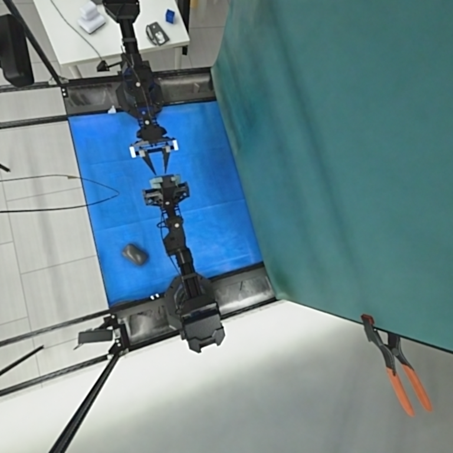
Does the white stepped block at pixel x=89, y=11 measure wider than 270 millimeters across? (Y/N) N
